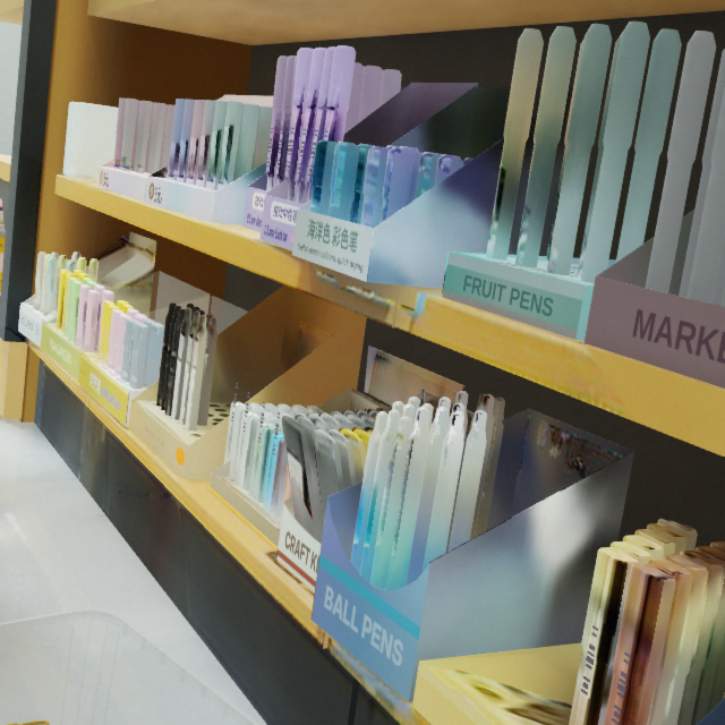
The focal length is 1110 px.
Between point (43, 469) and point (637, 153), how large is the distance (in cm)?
92.0

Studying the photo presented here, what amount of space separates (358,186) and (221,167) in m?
0.277

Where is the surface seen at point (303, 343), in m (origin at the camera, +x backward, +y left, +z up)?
(-1.024, 0.055, 0.017)

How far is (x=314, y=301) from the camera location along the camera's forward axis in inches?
39.62

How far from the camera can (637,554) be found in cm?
48.6

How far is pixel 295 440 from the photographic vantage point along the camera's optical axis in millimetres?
712

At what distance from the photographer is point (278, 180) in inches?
34.83

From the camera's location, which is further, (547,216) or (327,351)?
(327,351)

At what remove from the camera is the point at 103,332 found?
1.149 metres

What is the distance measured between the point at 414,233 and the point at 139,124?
0.648 metres

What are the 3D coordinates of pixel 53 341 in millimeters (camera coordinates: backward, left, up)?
(-1277, 354, 24)

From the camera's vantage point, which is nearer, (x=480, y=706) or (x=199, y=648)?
(x=480, y=706)

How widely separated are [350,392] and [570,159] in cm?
42.3

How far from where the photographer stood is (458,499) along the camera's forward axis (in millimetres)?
613

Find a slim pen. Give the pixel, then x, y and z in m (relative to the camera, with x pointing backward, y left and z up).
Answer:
(195, 377), at (-0.930, 0.139, -0.013)

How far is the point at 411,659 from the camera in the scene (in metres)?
0.570

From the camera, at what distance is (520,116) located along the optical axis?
571 mm

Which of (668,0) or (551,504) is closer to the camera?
(551,504)
